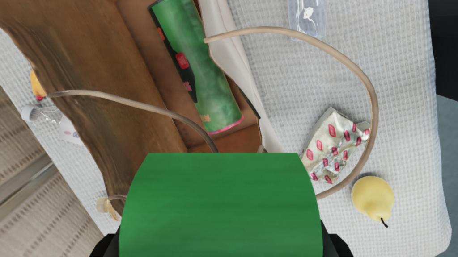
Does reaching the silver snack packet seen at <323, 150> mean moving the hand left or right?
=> Right
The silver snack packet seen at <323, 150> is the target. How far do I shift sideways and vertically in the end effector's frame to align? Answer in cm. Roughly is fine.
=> 17cm to the right and 14cm down
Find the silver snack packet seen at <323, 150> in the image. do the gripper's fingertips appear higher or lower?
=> Lower
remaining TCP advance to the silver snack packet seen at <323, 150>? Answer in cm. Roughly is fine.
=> Approx. 34cm
